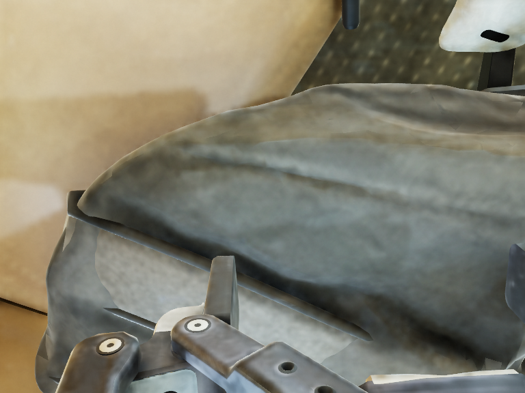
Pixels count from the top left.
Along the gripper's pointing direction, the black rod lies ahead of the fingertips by 15.2 cm.
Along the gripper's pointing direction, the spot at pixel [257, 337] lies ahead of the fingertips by 7.2 cm.
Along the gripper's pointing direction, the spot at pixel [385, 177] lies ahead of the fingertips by 5.7 cm.
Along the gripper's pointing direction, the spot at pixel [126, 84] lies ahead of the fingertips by 14.4 cm.
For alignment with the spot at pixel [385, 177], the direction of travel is right.
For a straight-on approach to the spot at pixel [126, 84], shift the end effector 11.2 cm to the left and 4.6 cm up.
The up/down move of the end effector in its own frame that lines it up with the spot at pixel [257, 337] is 7.8 cm down.
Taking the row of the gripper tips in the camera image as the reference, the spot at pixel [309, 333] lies below it.
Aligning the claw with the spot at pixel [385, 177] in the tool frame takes 2.1 cm to the right and 1.4 cm up.
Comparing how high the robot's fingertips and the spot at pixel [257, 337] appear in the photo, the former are higher.
